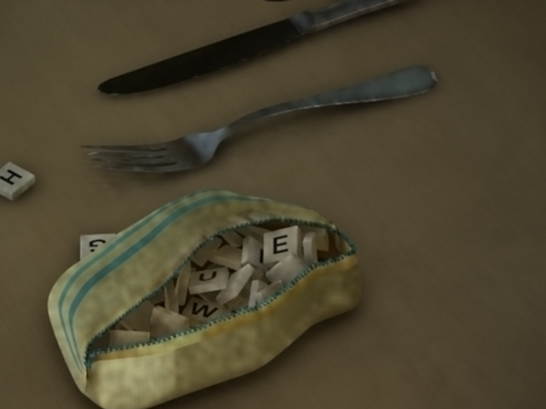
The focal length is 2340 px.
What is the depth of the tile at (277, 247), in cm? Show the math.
Physical size ~ 1.9 cm
Edges: (263, 251), (300, 242)
Apparent size = sqrt((300 - 263)**2 + (251 - 242)**2) = 38 px
Depth = focal length * physical size / apparent size = 2340 * 1.9 / 38 = 117.0 cm
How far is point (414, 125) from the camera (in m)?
1.30
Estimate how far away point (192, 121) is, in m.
1.30
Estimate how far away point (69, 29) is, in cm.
136.5
